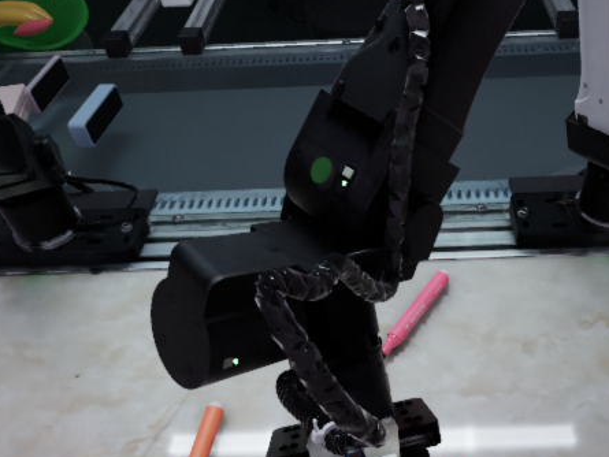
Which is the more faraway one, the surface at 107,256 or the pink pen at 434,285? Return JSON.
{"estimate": "surface at 107,256"}

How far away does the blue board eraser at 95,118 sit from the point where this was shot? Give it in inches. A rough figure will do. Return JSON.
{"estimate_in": 33}

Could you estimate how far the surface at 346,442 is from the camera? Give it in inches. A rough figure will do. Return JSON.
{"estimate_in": 10}

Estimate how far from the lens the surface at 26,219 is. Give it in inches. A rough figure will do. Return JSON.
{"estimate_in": 25}

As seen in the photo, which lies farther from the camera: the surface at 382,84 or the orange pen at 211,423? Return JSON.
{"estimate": "orange pen at 211,423"}

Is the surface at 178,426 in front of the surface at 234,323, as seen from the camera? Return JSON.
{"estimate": false}

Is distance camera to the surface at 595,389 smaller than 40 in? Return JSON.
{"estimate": true}

